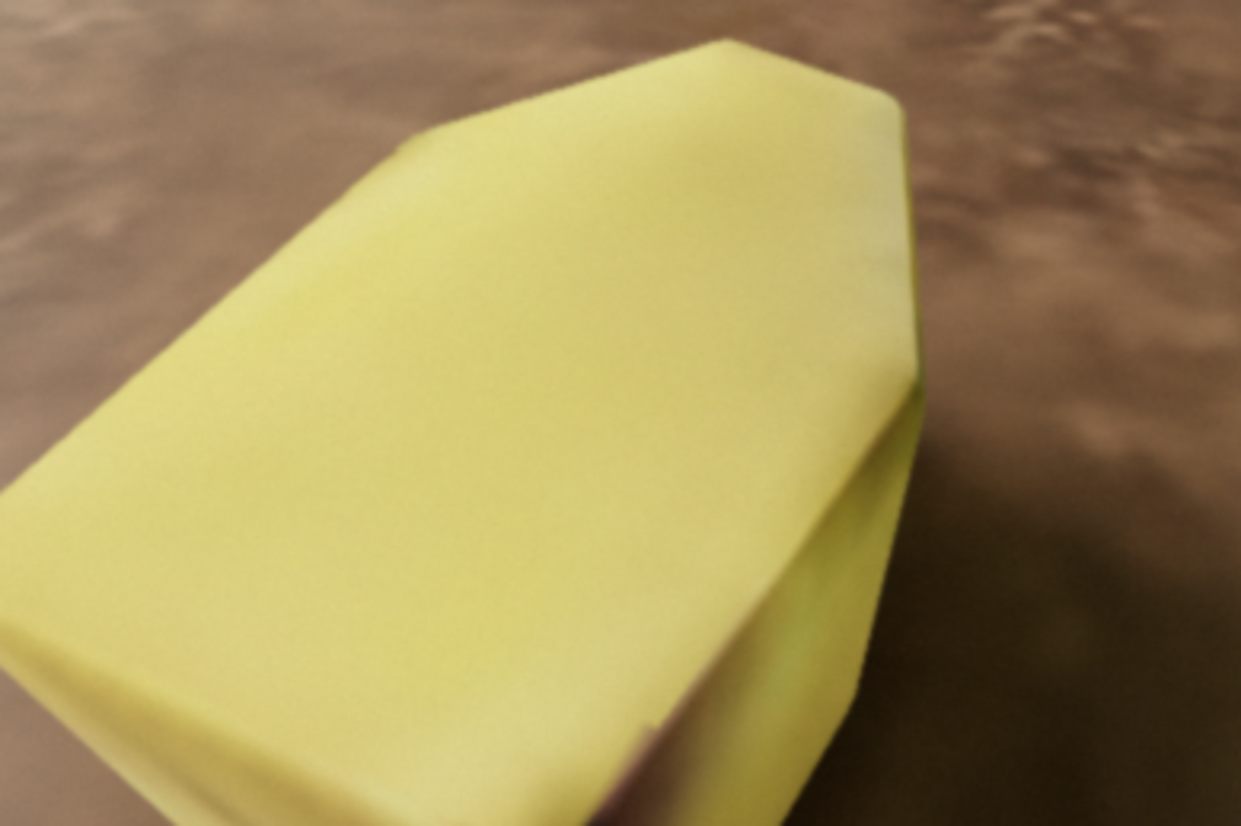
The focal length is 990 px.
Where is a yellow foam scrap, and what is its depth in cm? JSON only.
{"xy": [429, 639], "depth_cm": 5.3}
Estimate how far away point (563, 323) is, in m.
0.071
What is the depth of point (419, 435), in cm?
6.3
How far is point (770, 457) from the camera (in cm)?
6.3
